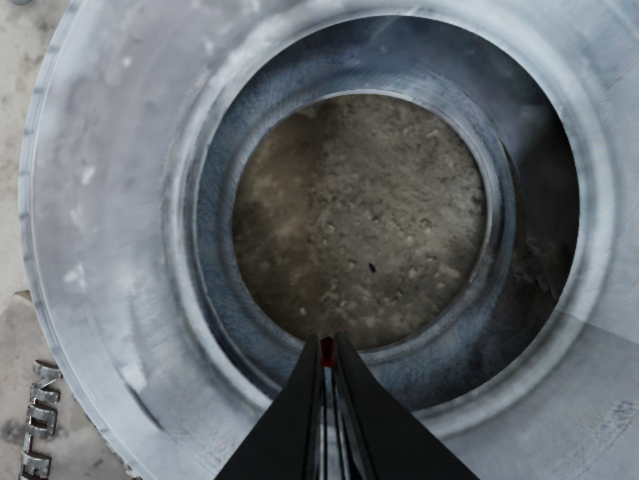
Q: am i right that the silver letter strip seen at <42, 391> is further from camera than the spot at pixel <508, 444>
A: yes
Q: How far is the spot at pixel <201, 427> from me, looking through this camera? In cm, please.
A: 15.2 cm
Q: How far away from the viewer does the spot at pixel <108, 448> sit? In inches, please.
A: 11.9 in
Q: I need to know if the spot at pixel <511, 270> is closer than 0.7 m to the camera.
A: yes
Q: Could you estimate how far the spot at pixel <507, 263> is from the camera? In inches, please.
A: 12.6 in
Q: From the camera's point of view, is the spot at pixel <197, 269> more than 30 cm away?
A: no
